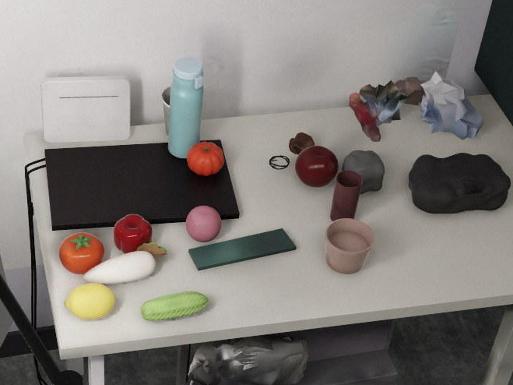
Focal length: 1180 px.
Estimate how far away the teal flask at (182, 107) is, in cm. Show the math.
Real size ≈ 6.5 cm
Edge pixels: (169, 107), (202, 108)
Apparent size = √((202 − 169)² + (108 − 107)²) = 33 px
Distance from the camera = focal length × real size / apparent size = 1180 × 6.5 / 33 = 232.4 cm
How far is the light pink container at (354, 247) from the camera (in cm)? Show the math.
Real size ≈ 10.7 cm
Edge pixels: (349, 218), (349, 274)
Apparent size = 274 − 218 = 56 px
Distance from the camera = focal length × real size / apparent size = 1180 × 10.7 / 56 = 225.5 cm
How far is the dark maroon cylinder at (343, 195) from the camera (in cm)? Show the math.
Real size ≈ 4.9 cm
Edge pixels: (333, 194), (358, 198)
Apparent size = √((358 − 333)² + (198 − 194)²) = 25 px
Distance from the camera = focal length × real size / apparent size = 1180 × 4.9 / 25 = 231.3 cm
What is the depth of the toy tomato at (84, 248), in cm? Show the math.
Real size ≈ 8.2 cm
Edge pixels: (62, 264), (99, 239)
Apparent size = √((99 − 62)² + (264 − 239)²) = 45 px
Distance from the camera = focal length × real size / apparent size = 1180 × 8.2 / 45 = 215.0 cm
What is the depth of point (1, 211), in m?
2.652
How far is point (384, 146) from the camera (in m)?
2.502
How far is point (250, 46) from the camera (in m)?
2.503
